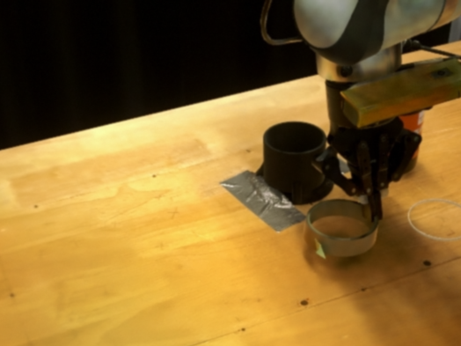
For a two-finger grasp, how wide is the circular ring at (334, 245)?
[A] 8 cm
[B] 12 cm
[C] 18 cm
[A]
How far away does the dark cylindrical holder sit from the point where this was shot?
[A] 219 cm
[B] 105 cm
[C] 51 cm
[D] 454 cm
[B]
